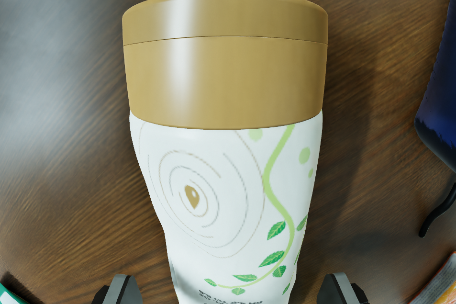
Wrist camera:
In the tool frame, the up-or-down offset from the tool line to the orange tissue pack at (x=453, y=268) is 32 millimetres down.
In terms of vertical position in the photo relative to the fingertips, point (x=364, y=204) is further up.
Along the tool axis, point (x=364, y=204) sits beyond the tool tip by 22 millimetres.
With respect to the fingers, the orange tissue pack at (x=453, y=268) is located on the right.
